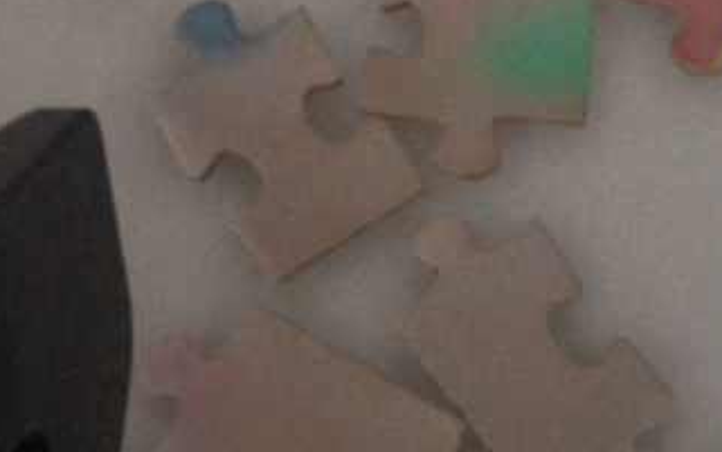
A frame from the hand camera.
Q1. What's the depth of point (671, 340) in this frame?
A1. 15.5 cm

Q2. What is the depth value of point (525, 124)?
A2. 16.1 cm

Q3. Between point (84, 338) and point (633, 100), which is nearer the lens?
A3. Point (84, 338)

